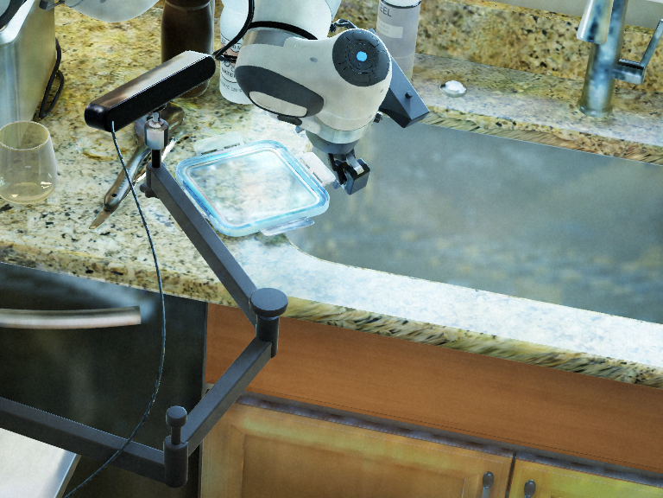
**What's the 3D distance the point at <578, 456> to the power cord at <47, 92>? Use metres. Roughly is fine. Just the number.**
0.9

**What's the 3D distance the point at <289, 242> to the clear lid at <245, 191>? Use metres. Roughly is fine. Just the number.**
0.1

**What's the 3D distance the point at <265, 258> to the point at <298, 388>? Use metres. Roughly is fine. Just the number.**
0.2

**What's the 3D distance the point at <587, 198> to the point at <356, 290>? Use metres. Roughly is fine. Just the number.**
0.5

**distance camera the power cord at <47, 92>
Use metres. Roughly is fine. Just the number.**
2.4

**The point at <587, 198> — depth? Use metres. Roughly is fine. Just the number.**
2.6

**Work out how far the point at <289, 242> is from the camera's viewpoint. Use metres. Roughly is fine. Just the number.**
2.2

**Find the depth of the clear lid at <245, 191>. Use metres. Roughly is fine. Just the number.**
2.3

